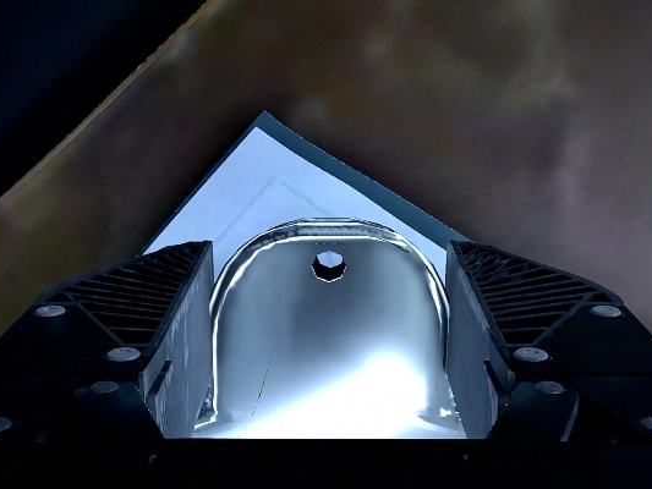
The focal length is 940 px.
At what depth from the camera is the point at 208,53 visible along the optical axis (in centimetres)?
27.0

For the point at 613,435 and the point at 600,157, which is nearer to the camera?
the point at 613,435

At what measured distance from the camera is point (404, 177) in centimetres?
27.3

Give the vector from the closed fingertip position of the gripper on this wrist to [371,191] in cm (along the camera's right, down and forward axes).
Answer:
(1.2, -2.6, 6.3)

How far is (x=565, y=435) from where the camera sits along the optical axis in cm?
10.8

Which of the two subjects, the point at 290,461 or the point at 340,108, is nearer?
the point at 290,461

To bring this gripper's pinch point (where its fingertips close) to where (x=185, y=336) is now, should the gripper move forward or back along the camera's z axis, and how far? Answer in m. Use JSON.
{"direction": "back", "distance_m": 0.042}

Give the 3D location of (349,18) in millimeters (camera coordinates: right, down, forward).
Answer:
(7, -65, 273)

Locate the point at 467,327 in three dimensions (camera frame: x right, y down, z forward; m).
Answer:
(0.024, 0.014, 0.161)

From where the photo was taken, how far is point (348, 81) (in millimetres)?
273

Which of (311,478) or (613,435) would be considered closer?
(311,478)

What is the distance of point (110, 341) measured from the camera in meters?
0.137

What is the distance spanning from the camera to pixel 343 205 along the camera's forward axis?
258 mm

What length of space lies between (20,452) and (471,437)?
97 mm

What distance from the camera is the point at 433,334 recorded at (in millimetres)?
187

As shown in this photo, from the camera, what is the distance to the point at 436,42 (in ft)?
0.902

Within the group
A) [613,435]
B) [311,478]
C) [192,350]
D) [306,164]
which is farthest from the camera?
[306,164]

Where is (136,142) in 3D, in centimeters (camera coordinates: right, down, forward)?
(-5.4, -2.9, 26.8)

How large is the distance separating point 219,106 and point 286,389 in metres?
0.106

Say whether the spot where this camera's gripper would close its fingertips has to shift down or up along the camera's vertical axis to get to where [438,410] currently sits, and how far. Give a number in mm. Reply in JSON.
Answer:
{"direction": "down", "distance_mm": 23}

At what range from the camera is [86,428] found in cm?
10.8

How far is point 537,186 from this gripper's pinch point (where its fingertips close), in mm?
102

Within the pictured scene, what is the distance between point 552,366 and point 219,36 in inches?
6.82

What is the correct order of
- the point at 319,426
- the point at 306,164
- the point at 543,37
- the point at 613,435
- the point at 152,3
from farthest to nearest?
the point at 152,3
the point at 543,37
the point at 306,164
the point at 319,426
the point at 613,435

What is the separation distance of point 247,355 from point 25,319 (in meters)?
0.054

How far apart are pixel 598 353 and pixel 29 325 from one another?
8.4 cm
